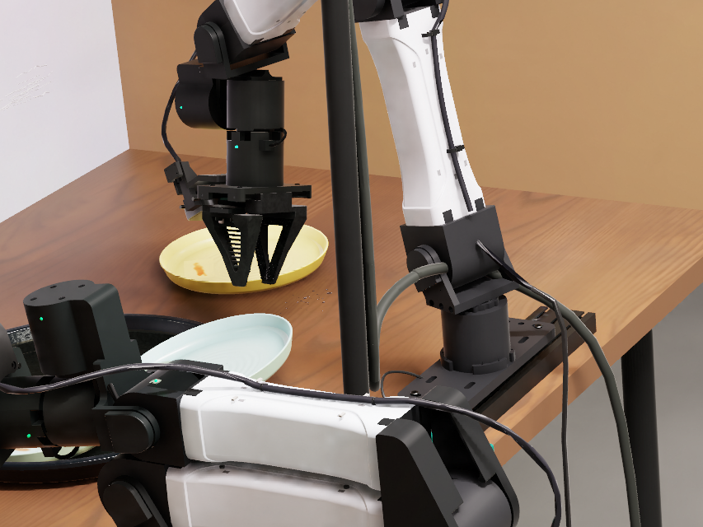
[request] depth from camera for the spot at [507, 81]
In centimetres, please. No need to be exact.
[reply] 306 centimeters
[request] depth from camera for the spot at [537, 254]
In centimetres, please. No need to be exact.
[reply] 291 centimeters
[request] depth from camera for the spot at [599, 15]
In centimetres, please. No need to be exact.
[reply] 297 centimeters
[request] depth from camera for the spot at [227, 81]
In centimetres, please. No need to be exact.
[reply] 268 centimeters
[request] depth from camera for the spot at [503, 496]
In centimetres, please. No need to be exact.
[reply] 199 centimeters
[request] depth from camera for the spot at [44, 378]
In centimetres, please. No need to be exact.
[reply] 214 centimeters
